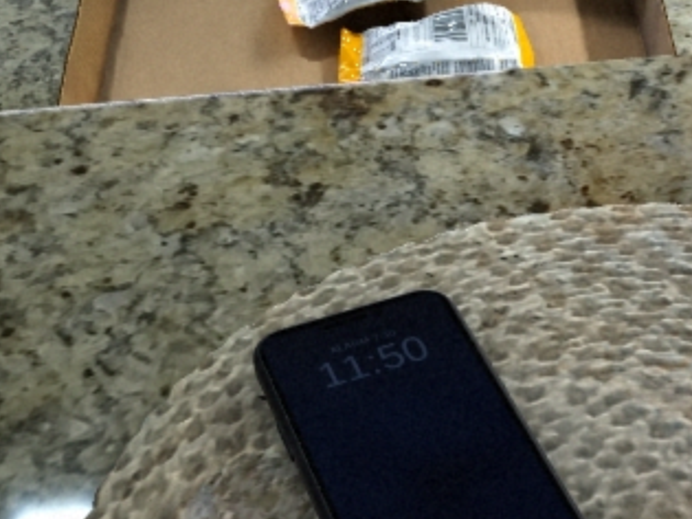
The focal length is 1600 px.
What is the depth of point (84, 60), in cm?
88.7
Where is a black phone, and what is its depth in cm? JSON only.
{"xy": [352, 388], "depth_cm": 53.3}
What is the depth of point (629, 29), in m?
0.940
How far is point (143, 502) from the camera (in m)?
0.516
